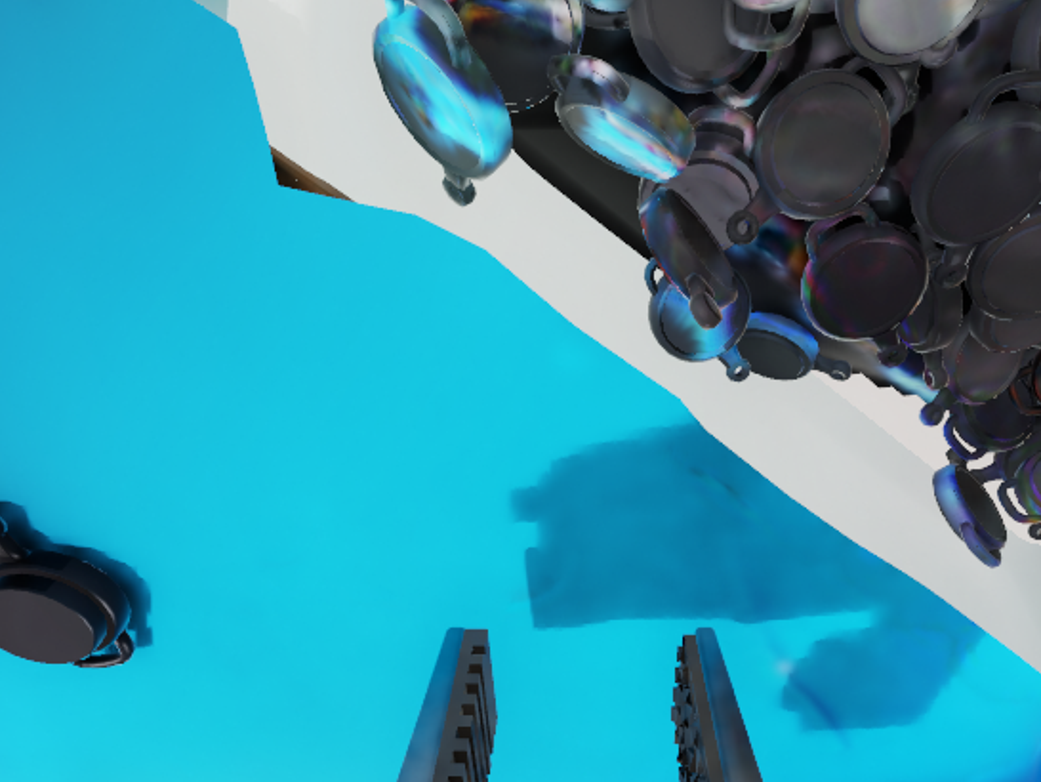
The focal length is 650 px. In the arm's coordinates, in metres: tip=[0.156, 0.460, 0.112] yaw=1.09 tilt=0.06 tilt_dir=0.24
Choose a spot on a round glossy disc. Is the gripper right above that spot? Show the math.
Round glossy disc: at (616, 105)
Going straight down, the gripper lands at: (577, 595)
Gap right in the image ~ 0.008 m
Gap up in the image ~ 0.086 m
Image right, in the arm's axes = (cos(yaw), sin(yaw)) = (cos(1.09), sin(1.09)) = (0.462, 0.887)
Image up, in the arm's axes = (-sin(yaw), cos(yaw)) = (-0.887, 0.462)
Move = gap right * image right + gap up * image up = 0.008 * (0.462, 0.887) + 0.086 * (-0.887, 0.462) = (-0.073, 0.047) m
New position = tip + move = (0.156, 0.460) + (-0.073, 0.047) = (0.083, 0.507) m
Length of the move = sqrt((-0.073)**2 + 0.047**2) = 0.087 m
Lined up (within 0.02 m)? 0.087 >= 0.02, so no
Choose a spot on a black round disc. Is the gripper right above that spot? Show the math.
Black round disc: at (75, 613)
Going straight down, the gripper lands at: (577, 595)
Gap right in the image ~ -0.092 m
Gap up in the image ~ 0.010 m (measured in the arm's xy plane; from this camera angle, the point appears below the landing spot)
Image right, in the arm's axes = (cos(yaw), sin(yaw)) = (cos(1.09), sin(1.09)) = (0.462, 0.887)
Image up, in the arm's axes = (-sin(yaw), cos(yaw)) = (-0.887, 0.462)
Move = gap right * image right + gap up * image up = -0.092 * (0.462, 0.887) + 0.010 * (-0.887, 0.462) = (-0.051, -0.077) m
New position = tip + move = (0.156, 0.460) + (-0.051, -0.077) = (0.105, 0.383) m
Length of the move = sqrt((-0.051)**2 + (-0.077)**2) = 0.092 m
Lined up (within 0.02 m)? 0.092 >= 0.02, so no
